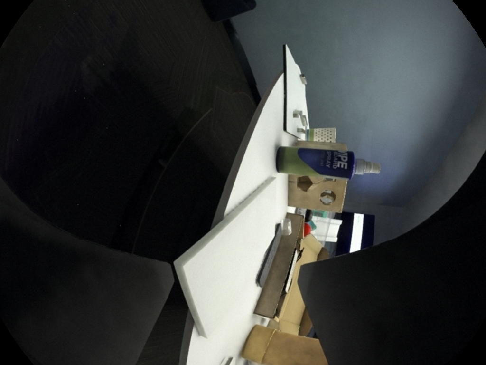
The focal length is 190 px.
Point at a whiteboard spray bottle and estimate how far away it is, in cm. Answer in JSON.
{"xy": [291, 164], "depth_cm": 31.9}
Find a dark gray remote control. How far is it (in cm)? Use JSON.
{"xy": [275, 240], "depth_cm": 36.8}
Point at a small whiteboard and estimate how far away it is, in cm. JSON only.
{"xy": [298, 101], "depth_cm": 48.3}
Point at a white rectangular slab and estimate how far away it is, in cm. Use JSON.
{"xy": [211, 262], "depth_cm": 15.4}
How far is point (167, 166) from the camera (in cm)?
107.7
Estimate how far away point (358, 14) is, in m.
0.89
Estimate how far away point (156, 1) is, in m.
0.69
